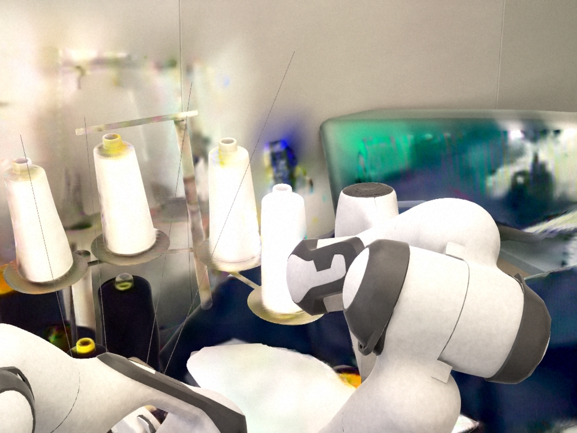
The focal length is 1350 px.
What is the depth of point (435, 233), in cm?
142.6
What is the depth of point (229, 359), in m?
2.34
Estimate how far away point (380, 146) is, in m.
2.65
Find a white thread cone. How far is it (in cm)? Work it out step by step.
Location: (242, 225)
Opposite edges: (233, 138), (235, 261)
Span in the image = √((235 - 233)² + (261 - 138)²) = 123 px
Real span ≈ 20.5 cm
Depth = focal length × real span / span in the image = 1350 × 20.5 / 123 = 225.0 cm
